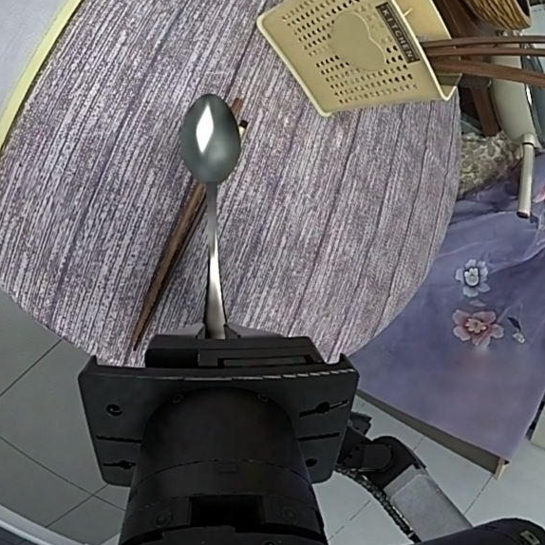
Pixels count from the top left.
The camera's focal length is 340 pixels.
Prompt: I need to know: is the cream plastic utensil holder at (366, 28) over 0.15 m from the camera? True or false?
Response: true

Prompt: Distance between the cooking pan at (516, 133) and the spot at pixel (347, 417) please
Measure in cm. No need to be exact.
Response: 87 cm

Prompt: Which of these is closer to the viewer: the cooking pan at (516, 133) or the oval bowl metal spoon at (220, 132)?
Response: The oval bowl metal spoon, I think.

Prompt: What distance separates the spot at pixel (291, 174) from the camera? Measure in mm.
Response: Around 348 mm.

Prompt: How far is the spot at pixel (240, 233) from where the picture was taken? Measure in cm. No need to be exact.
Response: Estimated at 33 cm.

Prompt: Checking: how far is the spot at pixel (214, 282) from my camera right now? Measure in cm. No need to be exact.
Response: Maybe 20 cm.

